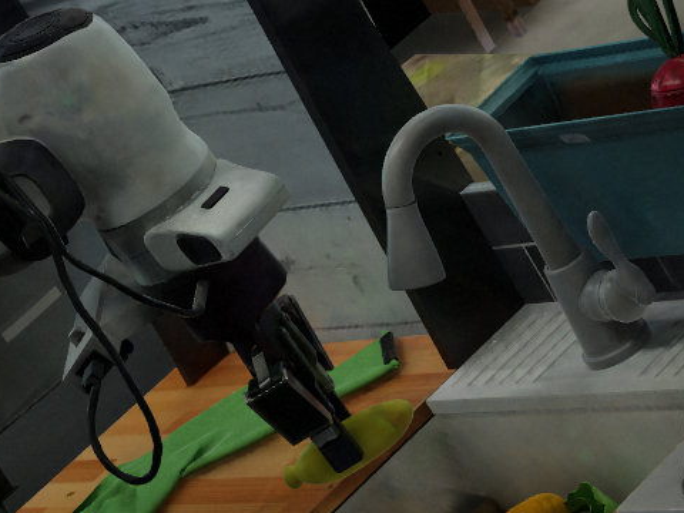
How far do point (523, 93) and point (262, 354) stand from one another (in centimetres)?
30.5

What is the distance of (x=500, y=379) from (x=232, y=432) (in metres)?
0.260

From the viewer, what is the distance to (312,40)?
97.66 inches

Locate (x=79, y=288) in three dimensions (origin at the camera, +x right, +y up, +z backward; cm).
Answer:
(-22.7, -2.8, -309.0)

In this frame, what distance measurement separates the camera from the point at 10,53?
7.314 ft

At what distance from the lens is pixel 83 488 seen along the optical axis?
2.741 metres

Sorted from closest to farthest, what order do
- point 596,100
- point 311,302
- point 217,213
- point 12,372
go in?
point 217,213 → point 596,100 → point 311,302 → point 12,372

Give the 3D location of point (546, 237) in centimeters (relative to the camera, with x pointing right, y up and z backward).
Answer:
(13.5, 1.3, -237.1)

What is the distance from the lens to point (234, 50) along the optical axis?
2.582 metres

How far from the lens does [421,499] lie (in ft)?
8.231

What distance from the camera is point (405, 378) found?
2.577 meters

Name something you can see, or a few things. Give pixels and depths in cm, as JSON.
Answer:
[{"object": "yellow banana", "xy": [365, 425], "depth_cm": 234.8}, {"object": "tap lever", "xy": [623, 304], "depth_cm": 235.3}, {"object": "gray faucet", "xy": [411, 267], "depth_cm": 232.3}]

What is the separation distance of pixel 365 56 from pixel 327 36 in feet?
0.115

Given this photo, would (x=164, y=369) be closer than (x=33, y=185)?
No

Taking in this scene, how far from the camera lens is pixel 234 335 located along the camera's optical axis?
90.19 inches

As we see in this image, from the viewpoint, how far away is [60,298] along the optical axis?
3074 millimetres

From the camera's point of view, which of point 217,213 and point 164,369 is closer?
point 217,213

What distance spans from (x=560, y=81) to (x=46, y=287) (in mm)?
738
